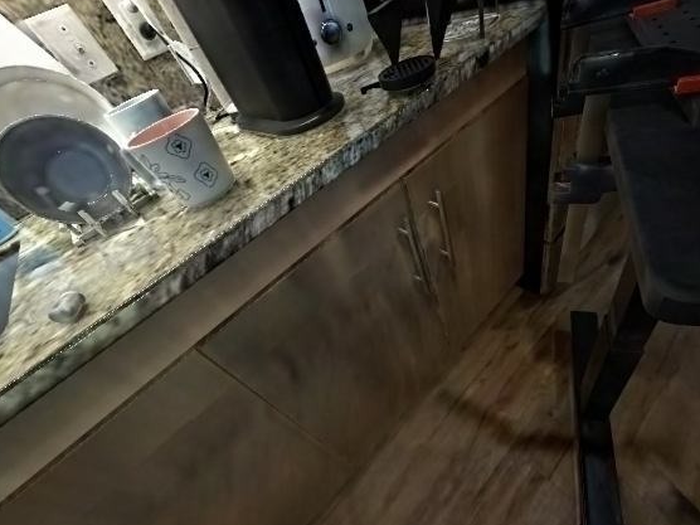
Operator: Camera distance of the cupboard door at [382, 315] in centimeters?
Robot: Approx. 67.7 cm.
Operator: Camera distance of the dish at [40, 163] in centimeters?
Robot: Approx. 52.2 cm.
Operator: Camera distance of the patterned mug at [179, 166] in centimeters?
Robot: Approx. 42.9 cm.
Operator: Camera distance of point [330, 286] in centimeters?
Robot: Approx. 56.1 cm.
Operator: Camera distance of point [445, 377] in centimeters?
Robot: Approx. 105.1 cm.
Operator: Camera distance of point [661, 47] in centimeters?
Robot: Approx. 22.3 cm.
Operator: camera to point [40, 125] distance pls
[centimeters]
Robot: Approx. 49.6 cm.
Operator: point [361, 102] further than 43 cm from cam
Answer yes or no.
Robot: Yes.
